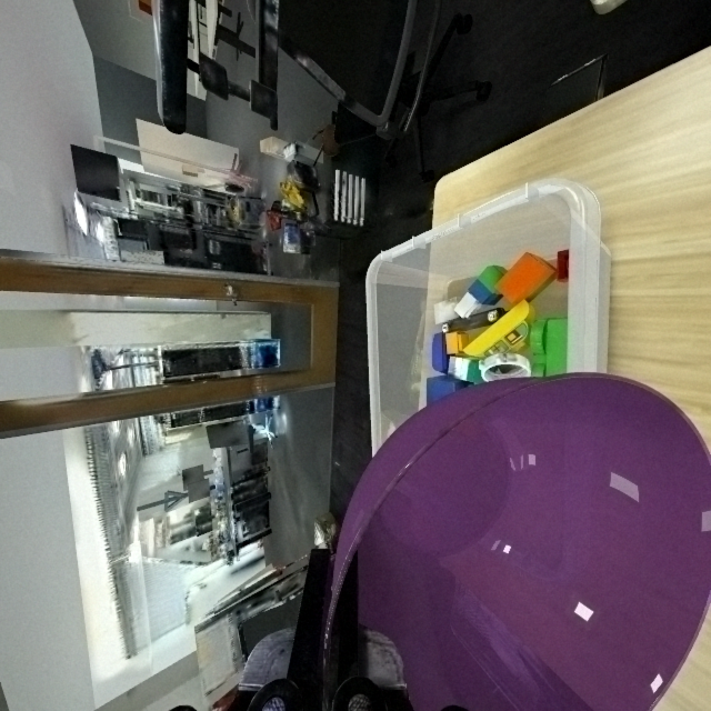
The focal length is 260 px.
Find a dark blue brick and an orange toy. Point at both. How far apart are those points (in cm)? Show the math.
Dark blue brick: pixel (440, 350), depth ≈ 40.6 cm
Orange toy: pixel (523, 279), depth ≈ 29.2 cm
Offset across the image ≈ 9.7 cm
Depth offset = 40.6 - 29.2 = 11.4 cm
Total distance = √(offset across the image² + depth offset²) = √(9.7² + 11.4²) = 15.0 cm
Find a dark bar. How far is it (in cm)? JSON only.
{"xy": [492, 314], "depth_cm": 32.9}
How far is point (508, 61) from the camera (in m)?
1.09
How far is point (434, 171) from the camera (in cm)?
142.9
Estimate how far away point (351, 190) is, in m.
1.70
